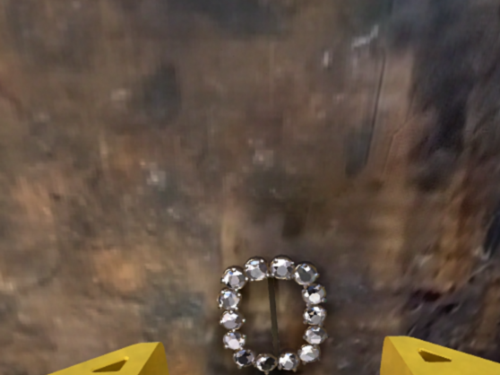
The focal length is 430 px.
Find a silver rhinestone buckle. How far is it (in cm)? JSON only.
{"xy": [254, 270], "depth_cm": 9.5}
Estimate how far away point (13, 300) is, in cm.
10.1
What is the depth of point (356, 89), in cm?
8.5
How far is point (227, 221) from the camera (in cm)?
9.5
